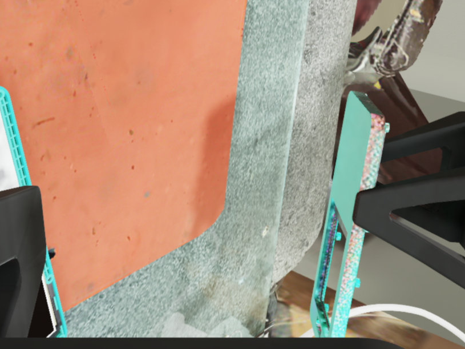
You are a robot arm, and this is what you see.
Along the approach vector, what's the offset from the TCP to the white cable @ (436, 319)? Tell me briefly. -> Around 0.309 m forward.
Tell me how much farther the gripper must advance to line up with the surface at (99, 148). Tell me briefly. -> That'd be 0.178 m.
How much should the hand move in the plane normal to the approach direction to point right at the white cable @ (436, 319)? Reply in plain English. -> 0.127 m to the right and 0.255 m down to line up with the white cable @ (436, 319).
Find the left/right offset of the surface at (99, 148) relative to the tips of the gripper. Tell me briefly. -> About 0.068 m to the left, I think.
